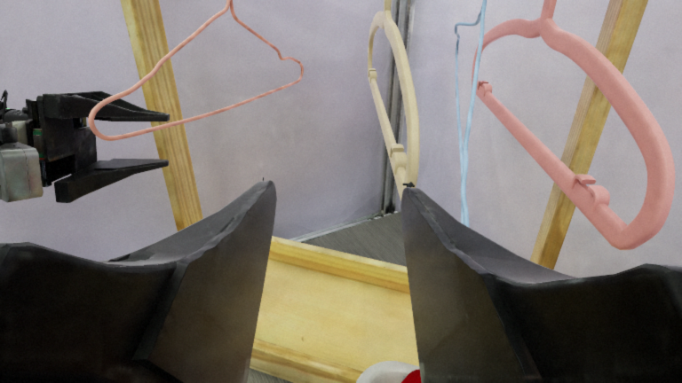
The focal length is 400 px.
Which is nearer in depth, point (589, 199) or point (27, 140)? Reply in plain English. Should be point (589, 199).
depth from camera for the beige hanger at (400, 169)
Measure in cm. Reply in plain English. Depth: 31 centimeters.
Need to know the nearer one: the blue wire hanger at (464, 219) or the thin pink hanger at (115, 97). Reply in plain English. The closer one is the blue wire hanger.
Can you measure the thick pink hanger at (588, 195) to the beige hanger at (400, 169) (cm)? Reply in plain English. approx 13 centimeters
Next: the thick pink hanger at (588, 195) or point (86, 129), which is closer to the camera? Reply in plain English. The thick pink hanger at (588, 195) is closer.
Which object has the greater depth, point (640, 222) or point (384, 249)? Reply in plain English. My answer is point (384, 249).
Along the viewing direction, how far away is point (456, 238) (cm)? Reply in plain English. Roughly 10 centimeters from the viewpoint.
